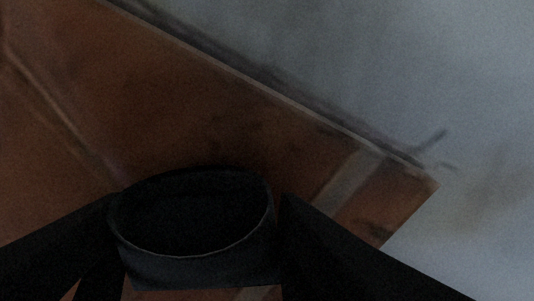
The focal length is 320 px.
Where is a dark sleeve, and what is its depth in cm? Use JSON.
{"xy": [179, 244], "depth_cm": 8.5}
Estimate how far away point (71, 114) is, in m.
0.085
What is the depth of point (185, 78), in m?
0.080
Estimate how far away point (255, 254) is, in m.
0.069
